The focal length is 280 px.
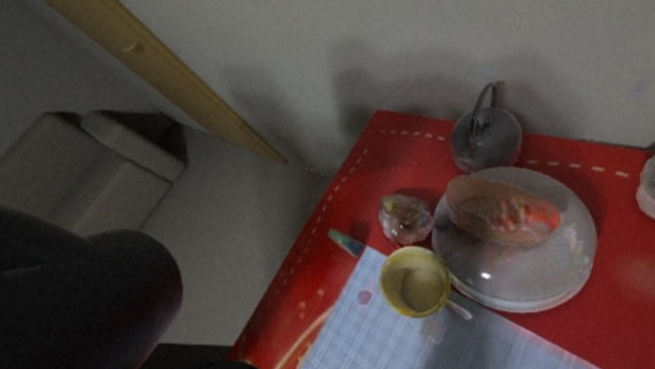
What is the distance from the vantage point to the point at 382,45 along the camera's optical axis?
1.818 feet

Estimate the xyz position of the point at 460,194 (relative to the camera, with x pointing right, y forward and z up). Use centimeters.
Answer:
(17.5, 36.1, -1.3)

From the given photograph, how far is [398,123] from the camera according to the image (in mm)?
683

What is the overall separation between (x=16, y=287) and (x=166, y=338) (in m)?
1.989

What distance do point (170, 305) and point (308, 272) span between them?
46.1 cm

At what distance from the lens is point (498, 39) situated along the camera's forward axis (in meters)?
0.423

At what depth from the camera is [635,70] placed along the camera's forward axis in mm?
363

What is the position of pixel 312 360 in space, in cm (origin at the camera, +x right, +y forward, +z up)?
(-2.7, 50.8, -32.3)

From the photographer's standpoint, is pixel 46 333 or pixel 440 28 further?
pixel 440 28

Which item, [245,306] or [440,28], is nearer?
[440,28]

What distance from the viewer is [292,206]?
1702 mm

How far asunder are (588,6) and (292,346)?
685 mm

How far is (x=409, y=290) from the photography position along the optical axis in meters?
0.486

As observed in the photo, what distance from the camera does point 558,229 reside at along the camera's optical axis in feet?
1.130

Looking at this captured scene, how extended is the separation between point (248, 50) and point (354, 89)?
37.4 centimetres

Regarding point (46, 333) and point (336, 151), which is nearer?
point (46, 333)

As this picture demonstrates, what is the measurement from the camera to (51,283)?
107 mm
